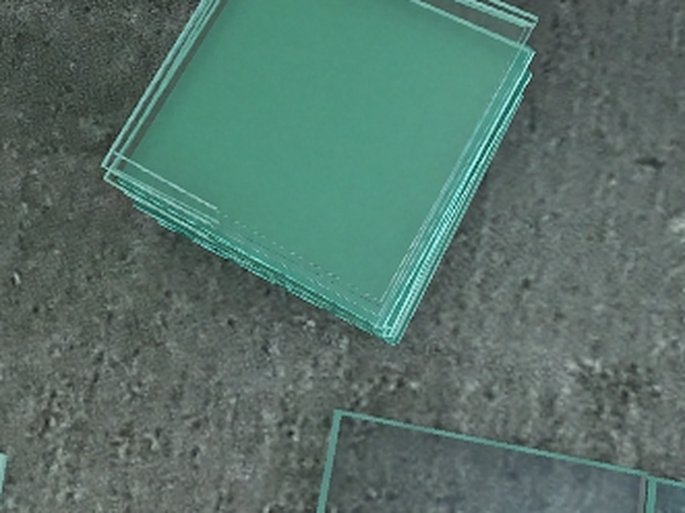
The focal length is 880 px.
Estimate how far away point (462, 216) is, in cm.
31.1
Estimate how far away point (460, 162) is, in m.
0.259
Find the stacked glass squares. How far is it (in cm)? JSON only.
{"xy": [290, 145], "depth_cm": 26.9}
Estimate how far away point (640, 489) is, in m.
0.276
